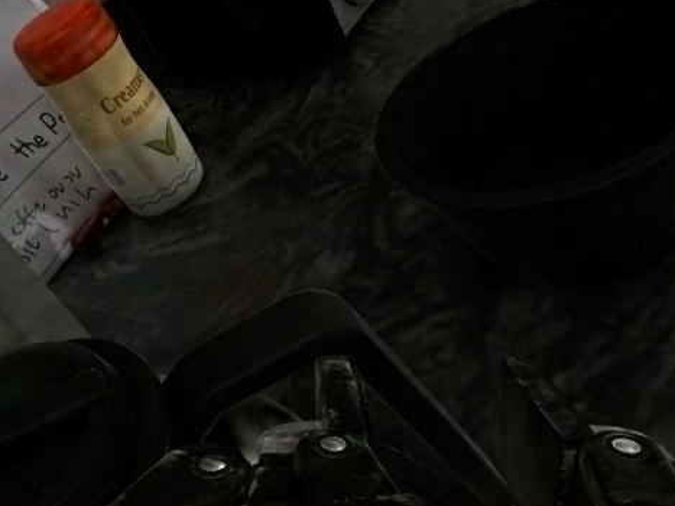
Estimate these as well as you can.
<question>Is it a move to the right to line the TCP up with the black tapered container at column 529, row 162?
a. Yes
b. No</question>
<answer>a</answer>
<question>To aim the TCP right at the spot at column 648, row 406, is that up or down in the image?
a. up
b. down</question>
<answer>b</answer>
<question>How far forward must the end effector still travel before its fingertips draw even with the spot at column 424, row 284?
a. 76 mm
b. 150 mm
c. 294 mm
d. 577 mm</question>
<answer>c</answer>
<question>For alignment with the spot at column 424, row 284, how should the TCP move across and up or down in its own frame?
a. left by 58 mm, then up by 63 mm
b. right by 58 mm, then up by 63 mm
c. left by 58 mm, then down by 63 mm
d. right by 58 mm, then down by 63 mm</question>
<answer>d</answer>
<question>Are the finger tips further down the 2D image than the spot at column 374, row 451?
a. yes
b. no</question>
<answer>b</answer>
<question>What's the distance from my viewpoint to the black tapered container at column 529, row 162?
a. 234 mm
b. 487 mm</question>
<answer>b</answer>
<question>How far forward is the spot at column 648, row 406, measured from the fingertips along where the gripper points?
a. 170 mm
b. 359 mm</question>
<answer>a</answer>
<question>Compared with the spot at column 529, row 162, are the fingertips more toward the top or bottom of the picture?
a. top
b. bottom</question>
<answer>b</answer>
